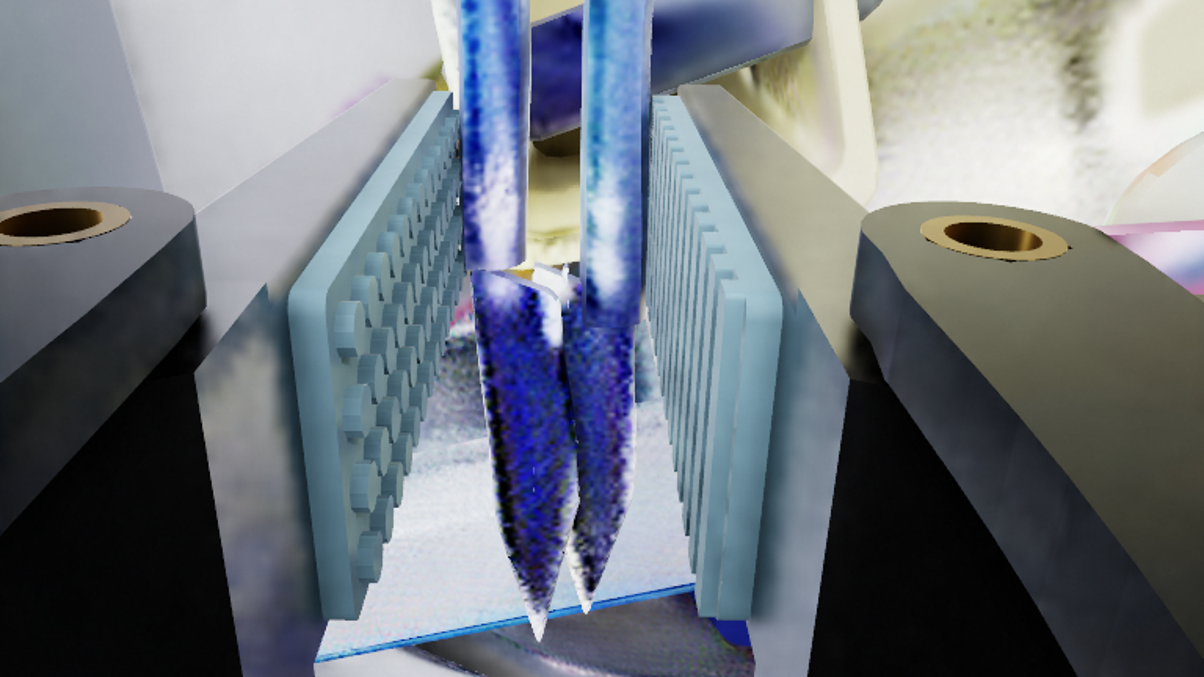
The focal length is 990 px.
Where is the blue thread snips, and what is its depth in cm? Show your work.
Position in the image: (533, 329)
Edges: (473, 320), (642, 320)
Size in the image = 642 - 473 = 169 px
Physical size ≈ 1.9 cm
Depth = focal length · physical size / size in the image = 990 · 1.9 / 169 = 11.1 cm
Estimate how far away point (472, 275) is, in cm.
10.8
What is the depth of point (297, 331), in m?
0.052
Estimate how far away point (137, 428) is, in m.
0.039
